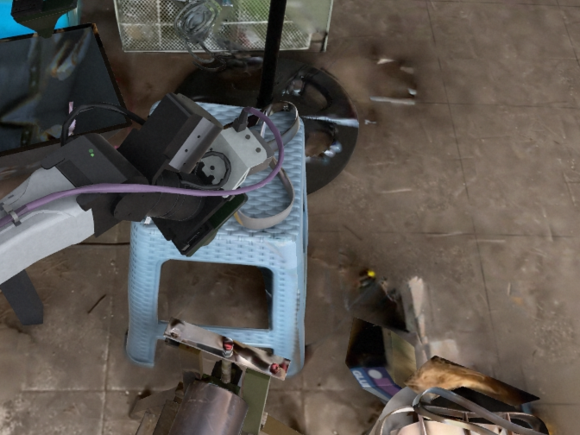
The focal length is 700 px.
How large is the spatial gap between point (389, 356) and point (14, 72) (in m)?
1.11

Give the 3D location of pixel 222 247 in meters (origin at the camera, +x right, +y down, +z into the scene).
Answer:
(-0.108, 0.047, 1.113)

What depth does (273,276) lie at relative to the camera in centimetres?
117.8

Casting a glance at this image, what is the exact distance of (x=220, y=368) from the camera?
0.97 m

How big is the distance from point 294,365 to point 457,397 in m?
0.39

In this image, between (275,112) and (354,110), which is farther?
(354,110)

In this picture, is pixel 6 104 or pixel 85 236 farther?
pixel 6 104

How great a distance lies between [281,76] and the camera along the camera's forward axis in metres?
1.87

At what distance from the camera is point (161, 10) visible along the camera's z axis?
71.41 inches

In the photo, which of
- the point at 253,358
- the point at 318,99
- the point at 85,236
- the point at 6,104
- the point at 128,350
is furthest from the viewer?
the point at 318,99

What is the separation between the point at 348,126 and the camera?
178.2 cm

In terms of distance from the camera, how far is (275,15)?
1.48 m

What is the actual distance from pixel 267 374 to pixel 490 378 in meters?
0.54

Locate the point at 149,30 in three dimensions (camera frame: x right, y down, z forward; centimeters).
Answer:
(-37.4, -49.9, 186.4)

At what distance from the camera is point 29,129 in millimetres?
1731

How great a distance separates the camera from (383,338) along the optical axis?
4.760ft

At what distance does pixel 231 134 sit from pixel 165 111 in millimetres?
120
